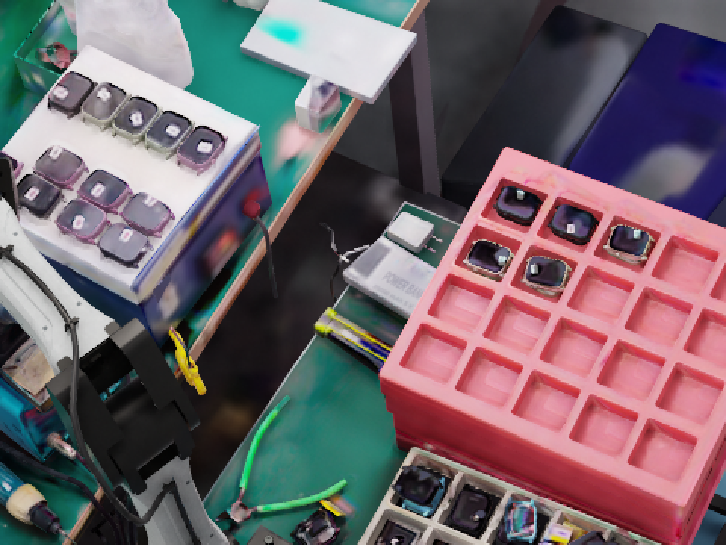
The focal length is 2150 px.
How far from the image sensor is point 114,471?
1.752m

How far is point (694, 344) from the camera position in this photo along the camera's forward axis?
2346 mm

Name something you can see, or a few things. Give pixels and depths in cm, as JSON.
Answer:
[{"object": "blue electric screwdriver", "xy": [27, 507], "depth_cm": 214.4}, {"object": "finished watch", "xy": [105, 106], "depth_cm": 222.4}, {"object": "pink foam tray", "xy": [561, 388], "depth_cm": 232.3}]

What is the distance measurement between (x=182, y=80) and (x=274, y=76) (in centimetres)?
13.3

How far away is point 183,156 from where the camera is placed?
7.171 feet

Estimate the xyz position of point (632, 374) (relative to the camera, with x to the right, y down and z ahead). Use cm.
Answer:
(29.4, 11.1, 233.3)

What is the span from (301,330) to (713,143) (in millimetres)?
664

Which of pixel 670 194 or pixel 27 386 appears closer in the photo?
pixel 27 386

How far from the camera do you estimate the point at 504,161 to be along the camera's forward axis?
8.051 ft

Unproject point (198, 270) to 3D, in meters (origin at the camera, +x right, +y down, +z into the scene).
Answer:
(-0.172, -0.002, 2.257)

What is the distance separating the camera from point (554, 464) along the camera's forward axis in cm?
229.4

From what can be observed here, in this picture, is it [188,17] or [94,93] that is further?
[188,17]

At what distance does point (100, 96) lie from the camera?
87.80 inches

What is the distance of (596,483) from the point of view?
2.282 metres

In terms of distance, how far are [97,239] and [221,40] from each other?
1.284 feet

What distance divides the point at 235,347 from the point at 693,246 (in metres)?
0.721

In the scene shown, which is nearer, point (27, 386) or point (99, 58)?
point (27, 386)

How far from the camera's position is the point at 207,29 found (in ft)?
8.095
